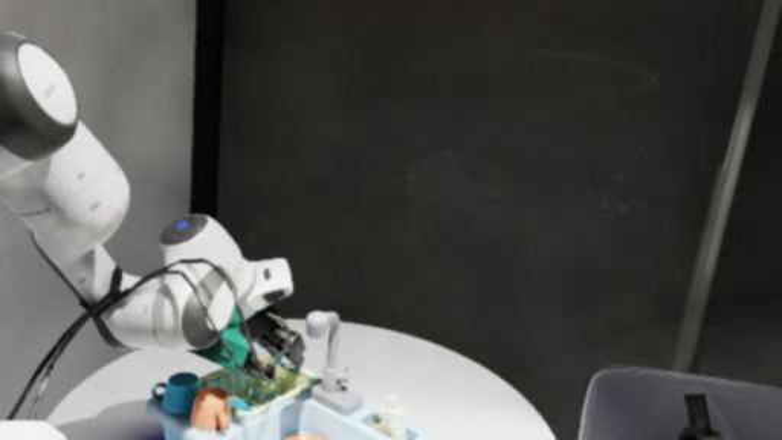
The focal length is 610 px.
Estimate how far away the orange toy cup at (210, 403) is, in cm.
90.0
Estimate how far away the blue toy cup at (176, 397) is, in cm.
91.5
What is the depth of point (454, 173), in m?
1.732
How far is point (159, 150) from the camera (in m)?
1.688
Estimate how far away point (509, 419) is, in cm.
120.8
